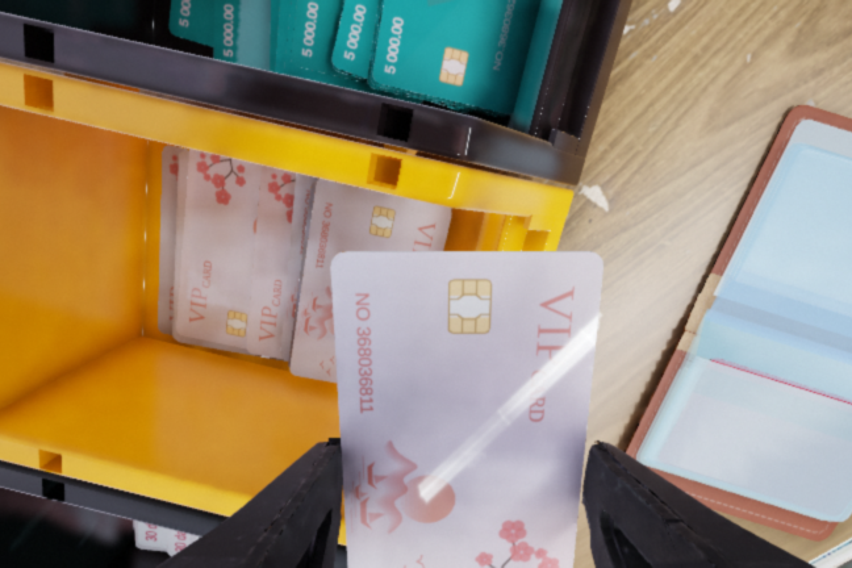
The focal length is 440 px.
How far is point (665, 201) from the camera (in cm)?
17.9
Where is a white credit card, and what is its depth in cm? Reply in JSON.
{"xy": [430, 333], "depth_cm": 9.0}
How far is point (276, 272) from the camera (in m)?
0.190
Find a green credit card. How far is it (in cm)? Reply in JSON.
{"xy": [356, 32], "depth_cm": 15.7}
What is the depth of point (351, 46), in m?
0.158
